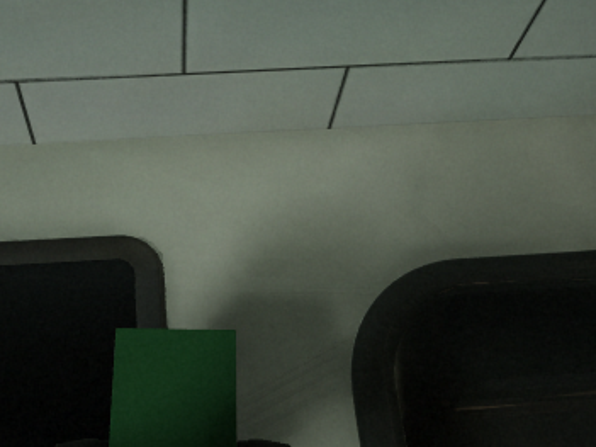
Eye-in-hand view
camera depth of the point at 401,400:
28.9 cm
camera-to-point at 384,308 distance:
25.9 cm
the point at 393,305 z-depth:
25.9 cm
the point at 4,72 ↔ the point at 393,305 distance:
13.2 cm
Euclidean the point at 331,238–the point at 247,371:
5.1 cm
